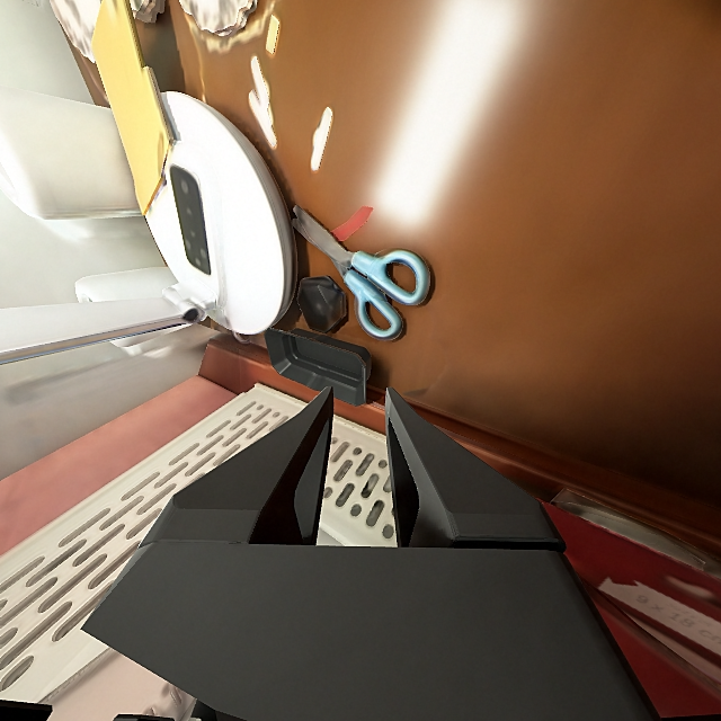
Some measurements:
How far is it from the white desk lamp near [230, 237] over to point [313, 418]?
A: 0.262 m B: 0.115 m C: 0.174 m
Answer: C
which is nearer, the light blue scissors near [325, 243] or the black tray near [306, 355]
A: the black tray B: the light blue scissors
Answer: B
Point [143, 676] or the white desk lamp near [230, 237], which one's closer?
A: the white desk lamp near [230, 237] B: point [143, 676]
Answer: B
